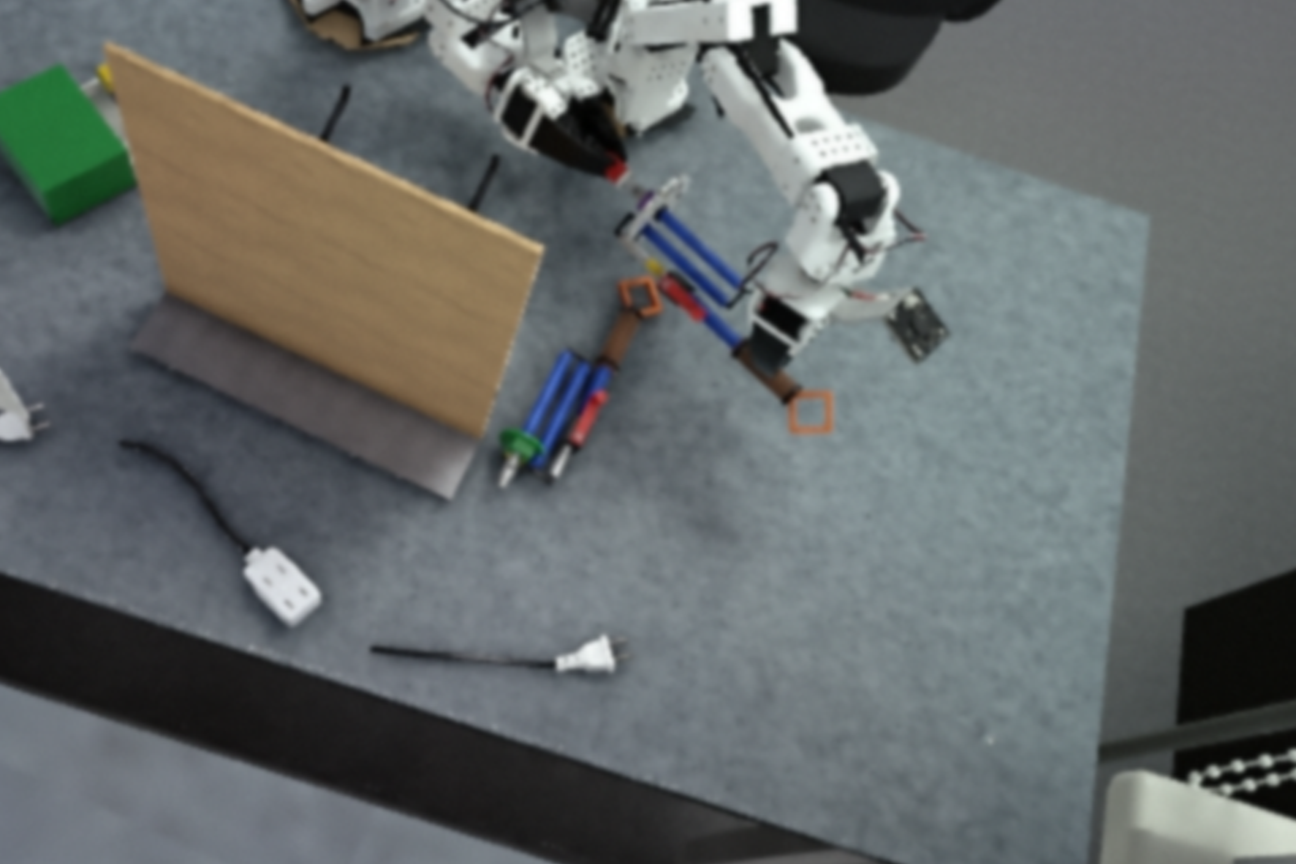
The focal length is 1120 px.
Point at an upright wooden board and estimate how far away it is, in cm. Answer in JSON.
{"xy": [392, 332], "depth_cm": 73.8}
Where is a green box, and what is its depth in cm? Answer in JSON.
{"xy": [33, 123], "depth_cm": 81.9}
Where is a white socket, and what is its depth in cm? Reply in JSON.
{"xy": [267, 582], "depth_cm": 76.8}
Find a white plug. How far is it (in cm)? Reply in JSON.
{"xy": [20, 425], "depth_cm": 77.4}
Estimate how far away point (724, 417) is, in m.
0.869
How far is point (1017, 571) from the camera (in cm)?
85.8
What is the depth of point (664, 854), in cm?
148.8
